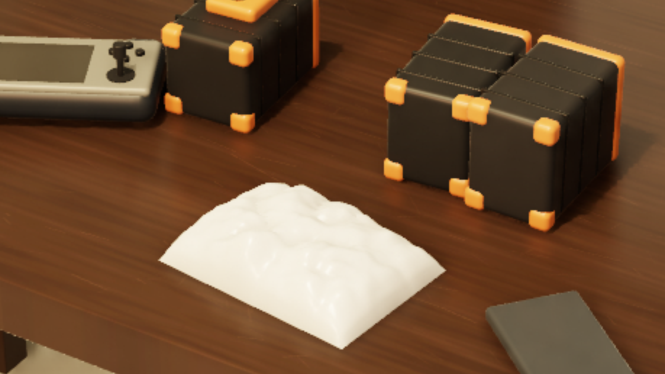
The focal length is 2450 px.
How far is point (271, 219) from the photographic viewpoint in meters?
1.816

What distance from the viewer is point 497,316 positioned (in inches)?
69.14

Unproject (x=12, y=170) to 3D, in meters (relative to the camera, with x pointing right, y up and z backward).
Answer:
(-0.253, 0.013, -1.940)

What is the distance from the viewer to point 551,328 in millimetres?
1744

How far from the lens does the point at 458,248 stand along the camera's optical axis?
1849 millimetres

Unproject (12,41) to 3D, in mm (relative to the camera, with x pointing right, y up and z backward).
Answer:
(-265, 121, -2031)

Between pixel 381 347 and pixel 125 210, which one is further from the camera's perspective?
pixel 125 210

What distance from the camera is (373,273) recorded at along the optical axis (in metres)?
1.776

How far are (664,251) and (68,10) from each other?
0.607m

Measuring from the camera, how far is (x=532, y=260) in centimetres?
183.6

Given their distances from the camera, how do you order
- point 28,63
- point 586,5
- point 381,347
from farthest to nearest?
point 586,5
point 28,63
point 381,347

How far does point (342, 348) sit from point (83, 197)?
279 mm

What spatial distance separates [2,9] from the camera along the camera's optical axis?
2.156 meters

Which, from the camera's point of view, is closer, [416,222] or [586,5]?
[416,222]

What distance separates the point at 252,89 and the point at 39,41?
194 mm

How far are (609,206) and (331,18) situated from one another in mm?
366

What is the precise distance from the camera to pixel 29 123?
6.553 feet

